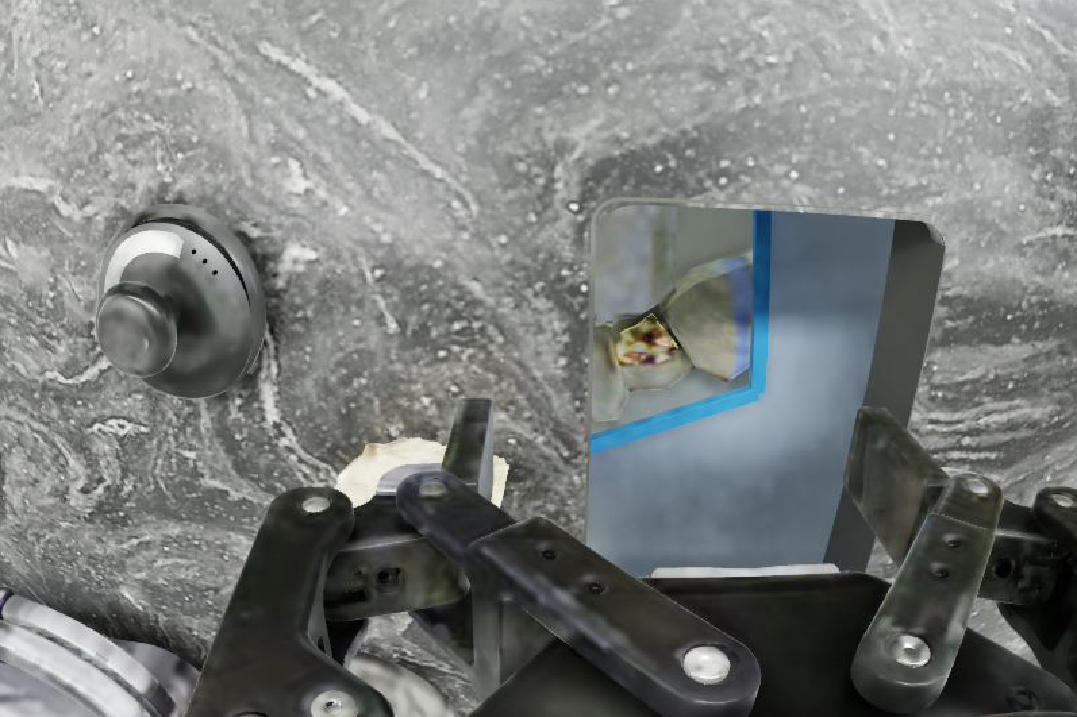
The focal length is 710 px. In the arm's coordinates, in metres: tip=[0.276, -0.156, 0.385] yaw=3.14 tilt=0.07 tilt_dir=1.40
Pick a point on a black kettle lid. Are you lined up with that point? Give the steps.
Black kettle lid: pixel (162, 269)
Where the gripper would land: (598, 158)
Gap right in the picture: about -0.182 m
Gap up in the picture: about 0.012 m (measured in the arm's xy plane; from this camera angle, the point appears below the landing spot)
Picture right, in the arm's axes = (cos(yaw), sin(yaw)) = (cos(3.14), sin(3.14)) = (-1.000, 0.002)
Picture up, in the arm's axes = (-sin(yaw), cos(yaw)) = (-0.002, -1.000)
Move = gap right * picture right + gap up * picture up = -0.182 * (-1.000, 0.002) + 0.012 * (-0.002, -1.000) = (0.182, -0.012) m
Target = tip + move = (0.276, -0.156) + (0.182, -0.012) = (0.458, -0.168) m
Length of the move = sqrt(0.182^2 + (-0.012)^2) = 0.182 m
Lined up (within 0.02 m)? 0.182 >= 0.02, so no
